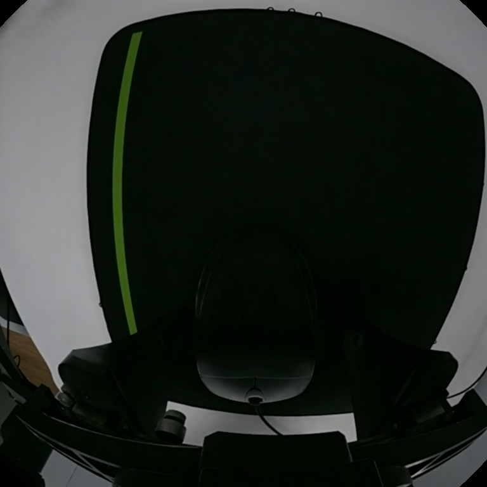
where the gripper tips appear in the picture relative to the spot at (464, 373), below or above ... above
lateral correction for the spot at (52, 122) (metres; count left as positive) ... +0.139
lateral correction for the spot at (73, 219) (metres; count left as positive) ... +0.120
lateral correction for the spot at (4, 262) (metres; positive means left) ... +0.259
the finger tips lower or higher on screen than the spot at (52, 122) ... lower
